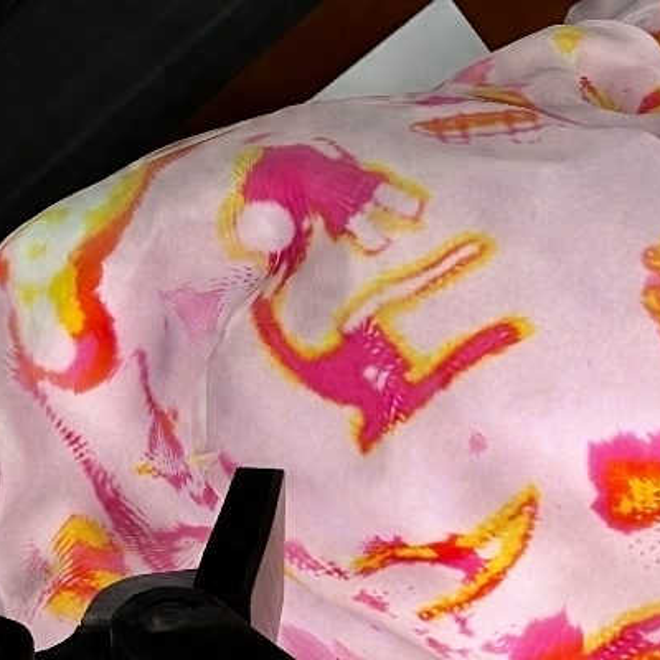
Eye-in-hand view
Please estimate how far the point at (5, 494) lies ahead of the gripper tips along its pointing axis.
approx. 14.4cm
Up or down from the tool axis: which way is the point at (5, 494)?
down
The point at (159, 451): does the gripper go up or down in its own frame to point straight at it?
down
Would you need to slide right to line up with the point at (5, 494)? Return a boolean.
false
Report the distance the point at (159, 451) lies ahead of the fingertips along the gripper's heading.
approx. 16.1cm
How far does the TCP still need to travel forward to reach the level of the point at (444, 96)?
approx. 19.1cm
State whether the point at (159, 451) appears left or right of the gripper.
left
